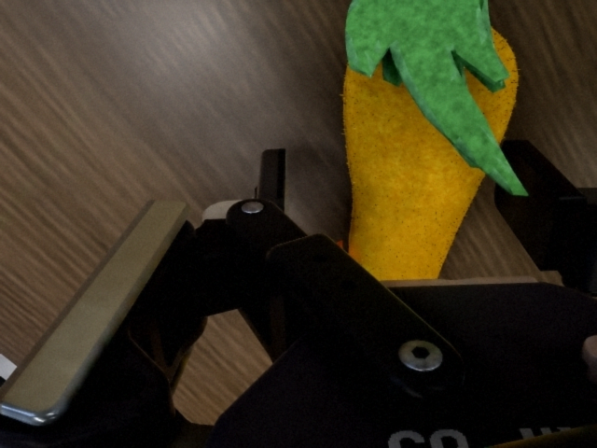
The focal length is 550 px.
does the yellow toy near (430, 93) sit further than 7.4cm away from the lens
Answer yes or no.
yes
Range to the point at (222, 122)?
approximately 17cm
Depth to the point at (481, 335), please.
approximately 9cm
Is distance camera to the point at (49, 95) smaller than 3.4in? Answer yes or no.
no
